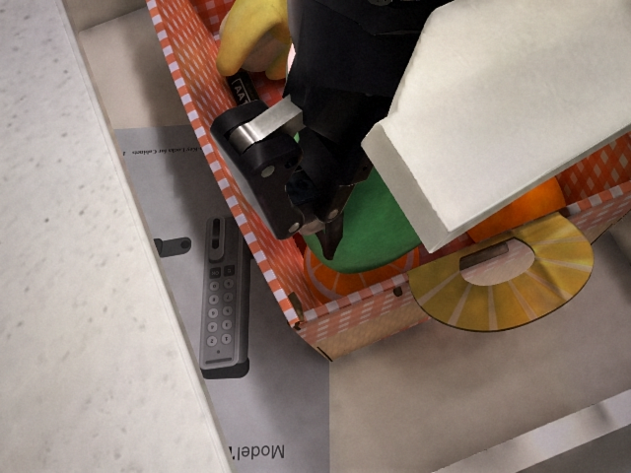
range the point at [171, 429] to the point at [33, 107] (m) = 0.159
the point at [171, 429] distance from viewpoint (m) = 0.405
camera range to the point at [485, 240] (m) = 0.492
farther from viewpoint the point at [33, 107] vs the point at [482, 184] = point at [33, 107]
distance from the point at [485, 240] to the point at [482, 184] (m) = 0.197
